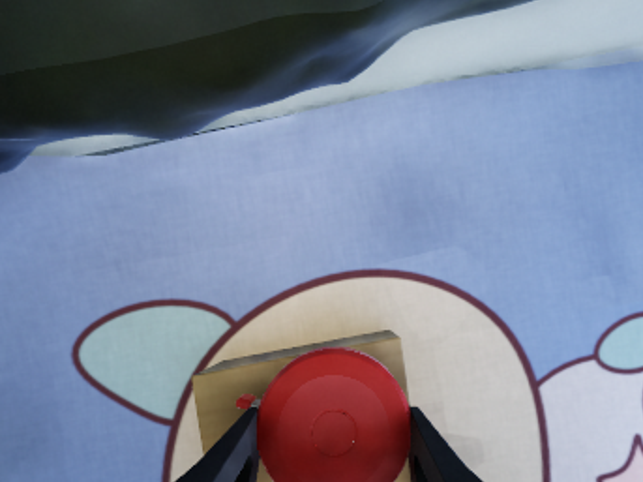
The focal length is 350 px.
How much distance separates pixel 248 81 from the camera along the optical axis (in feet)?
0.34

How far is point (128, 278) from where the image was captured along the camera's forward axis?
18.5cm

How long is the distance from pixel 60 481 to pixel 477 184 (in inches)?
10.17

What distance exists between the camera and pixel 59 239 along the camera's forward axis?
18.6 cm

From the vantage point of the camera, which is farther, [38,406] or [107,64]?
[38,406]

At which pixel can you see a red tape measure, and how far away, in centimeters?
(308, 445), 10.6 centimeters

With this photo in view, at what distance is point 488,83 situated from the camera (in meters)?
0.18

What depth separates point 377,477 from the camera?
0.10 metres

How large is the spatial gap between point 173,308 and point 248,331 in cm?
4.0

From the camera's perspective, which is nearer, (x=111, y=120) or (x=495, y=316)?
(x=111, y=120)

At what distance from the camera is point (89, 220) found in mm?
186

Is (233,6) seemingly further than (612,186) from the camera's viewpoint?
No

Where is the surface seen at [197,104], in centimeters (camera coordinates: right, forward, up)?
(-3.5, 11.1, 3.9)

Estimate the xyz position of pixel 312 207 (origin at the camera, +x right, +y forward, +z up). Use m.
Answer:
(-0.004, 0.182, 0.016)

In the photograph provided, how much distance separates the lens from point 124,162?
184mm

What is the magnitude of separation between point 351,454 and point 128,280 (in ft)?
0.46

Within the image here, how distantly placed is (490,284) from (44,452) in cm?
24.1

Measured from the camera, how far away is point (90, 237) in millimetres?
186
